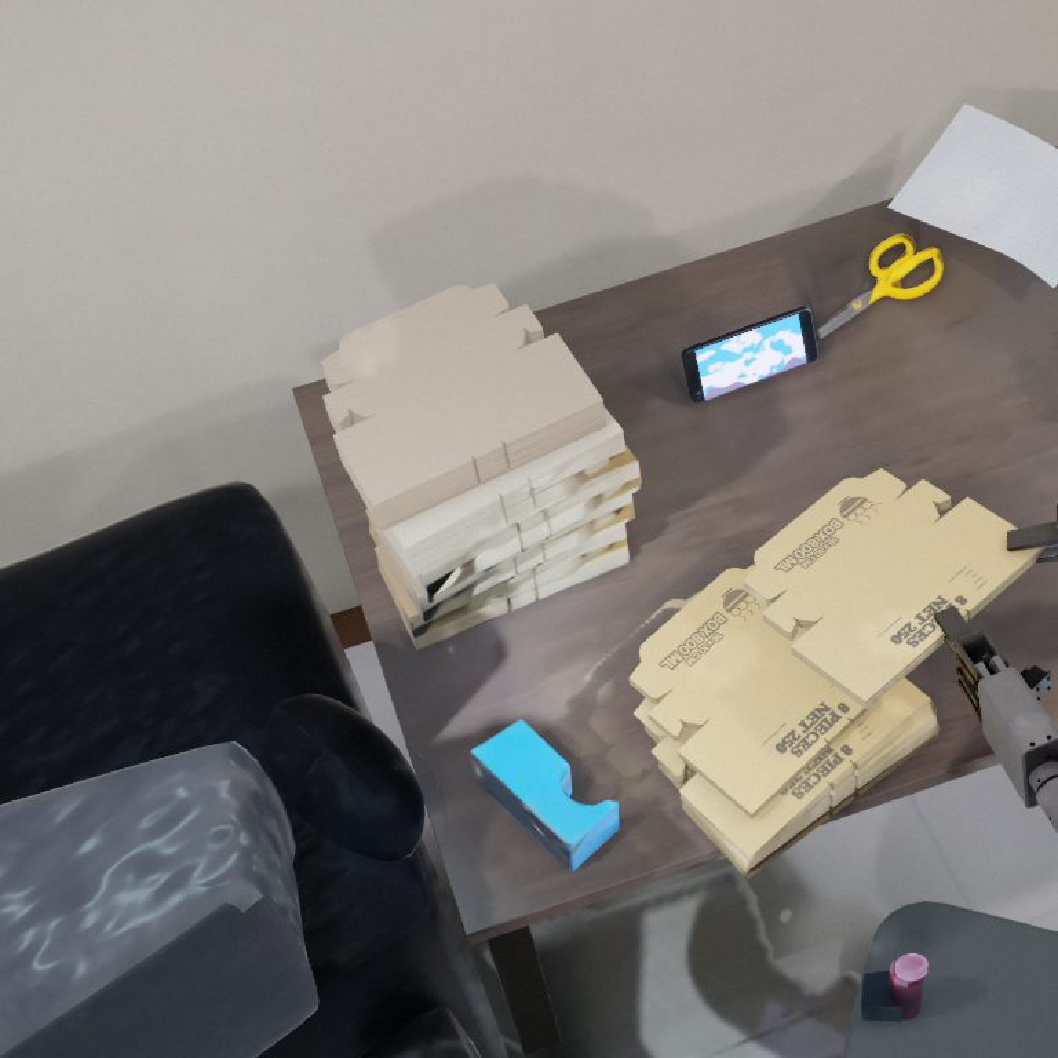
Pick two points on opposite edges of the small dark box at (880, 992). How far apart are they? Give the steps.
Actual span ~ 5.6 cm
Endpoints: (880, 971), (880, 1020)
Span in pixels = 1020 - 971 = 49 px
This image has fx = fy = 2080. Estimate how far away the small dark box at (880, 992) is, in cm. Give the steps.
Depth = focal length * actual span / span in pixels = 2080 * 5.6 / 49 = 237.7 cm
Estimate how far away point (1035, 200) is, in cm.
251.9
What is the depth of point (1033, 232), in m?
2.501
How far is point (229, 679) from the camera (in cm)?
220.9
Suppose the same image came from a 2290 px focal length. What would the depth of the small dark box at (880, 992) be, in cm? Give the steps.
Depth = focal length * actual span / span in pixels = 2290 * 5.6 / 49 = 261.7 cm
